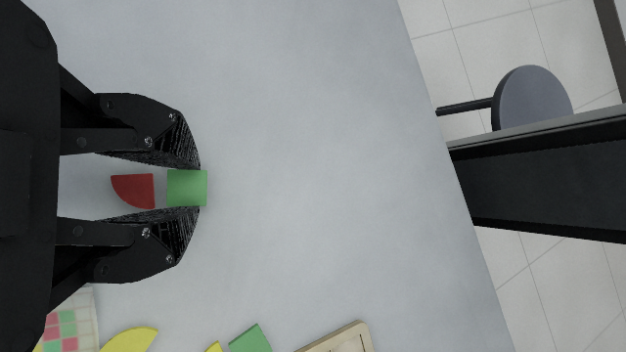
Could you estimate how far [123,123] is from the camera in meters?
0.110

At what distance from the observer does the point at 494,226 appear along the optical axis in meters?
0.464

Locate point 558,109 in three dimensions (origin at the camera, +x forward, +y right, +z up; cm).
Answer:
(80.4, 69.8, 19.1)

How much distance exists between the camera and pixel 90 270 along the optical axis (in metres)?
0.095

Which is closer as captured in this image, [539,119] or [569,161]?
[569,161]

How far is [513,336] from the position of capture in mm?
1328

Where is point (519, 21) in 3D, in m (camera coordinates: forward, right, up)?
(1.468, 1.076, 0.807)

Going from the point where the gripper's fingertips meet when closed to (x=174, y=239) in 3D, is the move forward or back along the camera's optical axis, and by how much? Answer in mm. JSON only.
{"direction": "back", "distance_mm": 49}

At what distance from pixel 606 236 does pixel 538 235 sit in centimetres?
137.3

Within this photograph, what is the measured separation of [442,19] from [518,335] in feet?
5.009

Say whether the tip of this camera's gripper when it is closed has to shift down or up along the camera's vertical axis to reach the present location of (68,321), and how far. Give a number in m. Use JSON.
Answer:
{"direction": "down", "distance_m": 0.083}

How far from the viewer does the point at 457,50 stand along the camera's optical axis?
1306mm

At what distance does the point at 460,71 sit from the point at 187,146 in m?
1.445

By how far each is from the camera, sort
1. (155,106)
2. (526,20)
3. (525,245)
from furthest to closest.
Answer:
1. (526,20)
2. (525,245)
3. (155,106)

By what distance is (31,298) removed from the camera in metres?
0.062

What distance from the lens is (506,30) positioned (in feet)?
4.685

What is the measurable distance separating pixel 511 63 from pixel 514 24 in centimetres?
20.9

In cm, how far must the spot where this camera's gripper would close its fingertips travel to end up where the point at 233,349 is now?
12.2

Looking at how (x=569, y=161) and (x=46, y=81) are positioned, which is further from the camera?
(x=569, y=161)

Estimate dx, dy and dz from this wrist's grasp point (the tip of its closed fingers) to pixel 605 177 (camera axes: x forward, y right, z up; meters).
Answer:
(0.115, 0.405, 0.007)

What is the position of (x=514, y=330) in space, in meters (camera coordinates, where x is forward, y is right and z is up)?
(1.334, 0.955, -0.729)

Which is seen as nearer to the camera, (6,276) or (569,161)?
(6,276)

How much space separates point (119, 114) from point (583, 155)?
43.7cm

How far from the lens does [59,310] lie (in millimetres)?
176

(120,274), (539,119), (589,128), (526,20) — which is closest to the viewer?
(120,274)

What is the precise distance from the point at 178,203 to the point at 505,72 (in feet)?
5.561

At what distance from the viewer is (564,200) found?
13.97 inches
